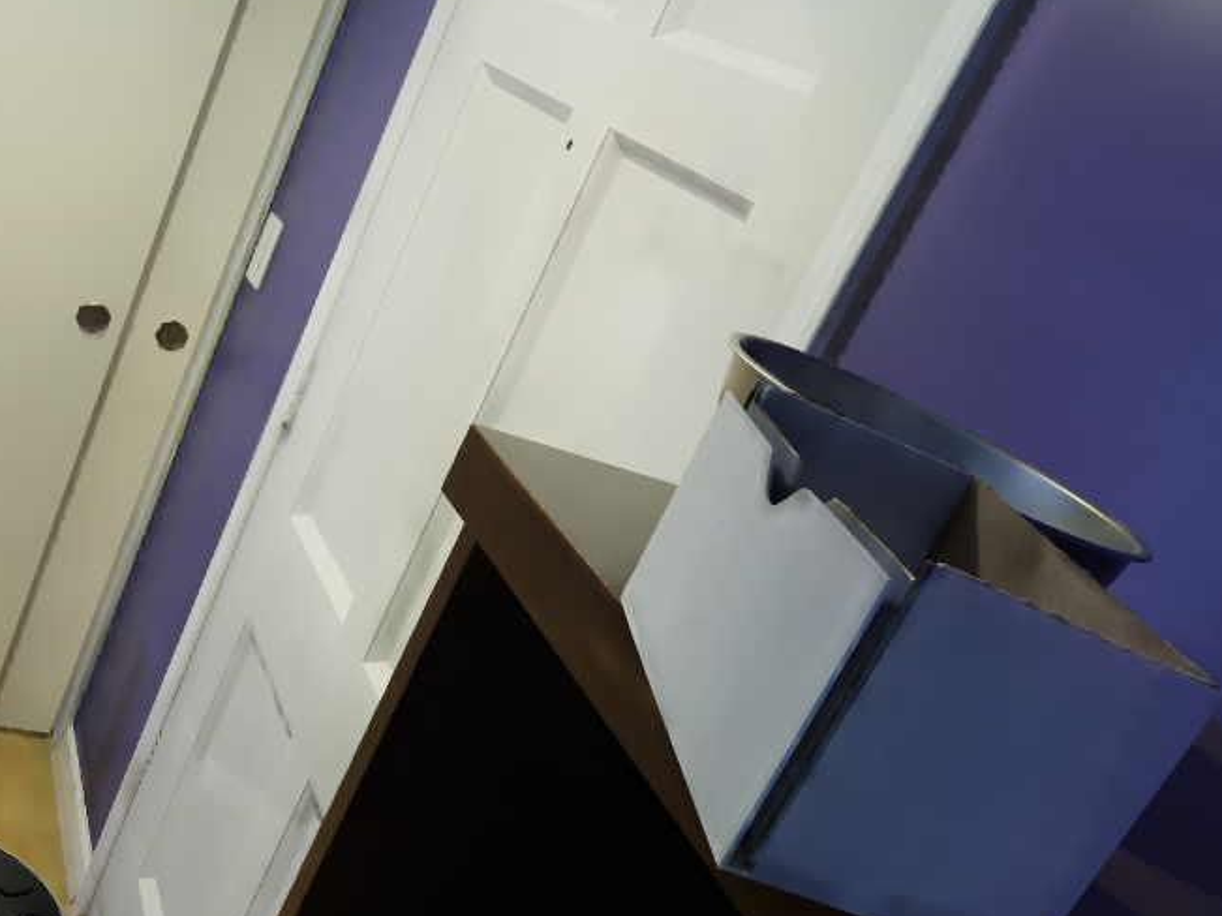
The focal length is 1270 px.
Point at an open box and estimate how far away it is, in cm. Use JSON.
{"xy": [913, 778], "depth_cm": 28.6}
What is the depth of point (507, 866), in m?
0.66
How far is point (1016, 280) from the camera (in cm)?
84.4
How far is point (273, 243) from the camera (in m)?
2.19
